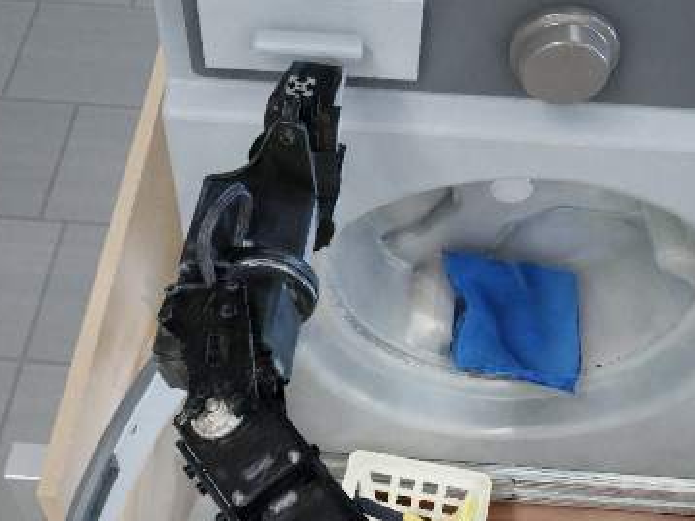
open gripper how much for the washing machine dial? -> around 49mm
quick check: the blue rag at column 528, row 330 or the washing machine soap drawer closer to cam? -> the washing machine soap drawer
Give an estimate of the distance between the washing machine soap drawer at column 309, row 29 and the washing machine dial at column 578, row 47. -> around 120mm
